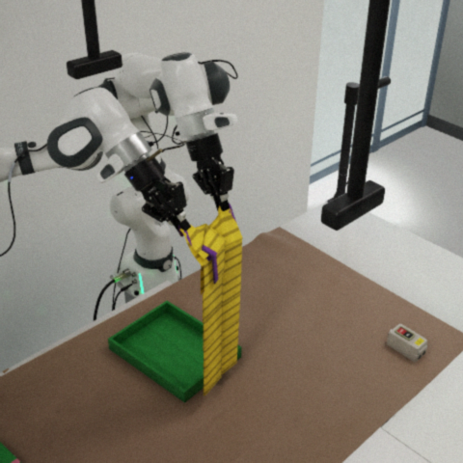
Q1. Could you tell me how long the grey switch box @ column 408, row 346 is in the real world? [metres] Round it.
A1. 0.1 m

